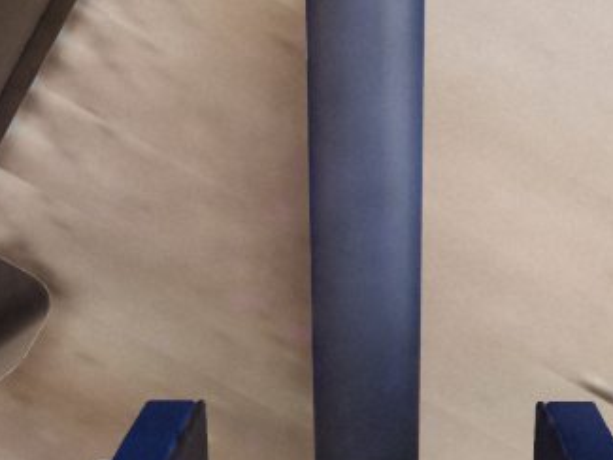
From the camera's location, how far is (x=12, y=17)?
24.3 centimetres

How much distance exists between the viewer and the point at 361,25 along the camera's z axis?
0.471 ft

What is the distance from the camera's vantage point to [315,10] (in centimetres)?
14.5

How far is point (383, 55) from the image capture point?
0.145 m

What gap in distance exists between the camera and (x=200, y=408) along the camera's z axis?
17.1 cm

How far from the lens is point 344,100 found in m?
0.147

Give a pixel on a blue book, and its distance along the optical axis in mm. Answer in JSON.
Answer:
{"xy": [359, 48], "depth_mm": 145}

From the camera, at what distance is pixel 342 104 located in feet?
0.484

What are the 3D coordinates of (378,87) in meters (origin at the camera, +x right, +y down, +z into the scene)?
(0.013, -0.025, 0.146)

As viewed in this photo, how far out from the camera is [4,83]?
265 millimetres
